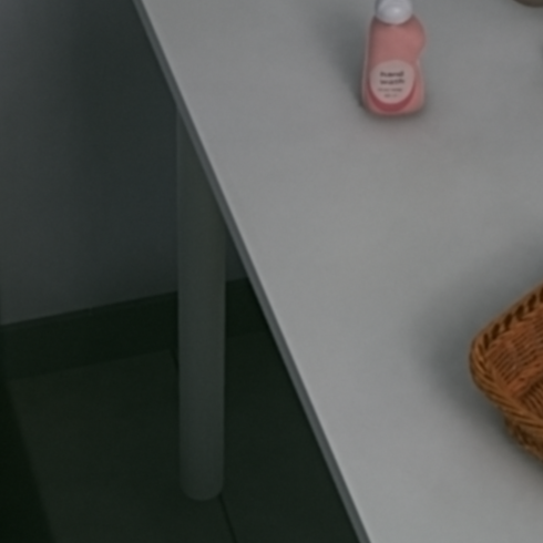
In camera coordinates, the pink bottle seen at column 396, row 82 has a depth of 2.27 m.
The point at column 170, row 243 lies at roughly 3.01 m from the camera.
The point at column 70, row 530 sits 2.95 m from the camera.
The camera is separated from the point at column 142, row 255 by 3.01 m.
